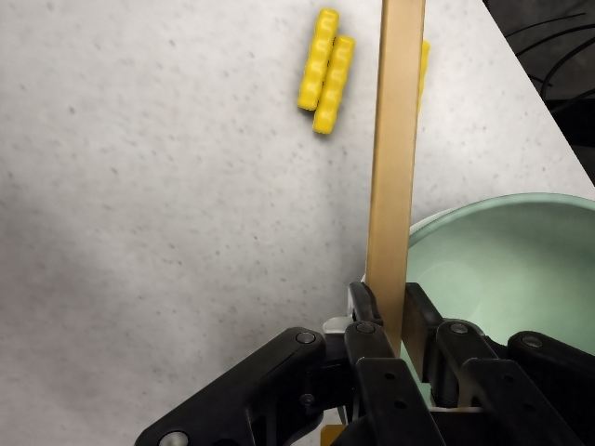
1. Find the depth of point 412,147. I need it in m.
0.146 m
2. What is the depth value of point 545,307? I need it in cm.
25.5 cm
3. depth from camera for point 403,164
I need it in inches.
5.8 in
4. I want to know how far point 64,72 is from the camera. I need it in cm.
23.4 cm
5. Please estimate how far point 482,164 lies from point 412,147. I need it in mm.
131 mm
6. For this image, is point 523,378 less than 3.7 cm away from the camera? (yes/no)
no
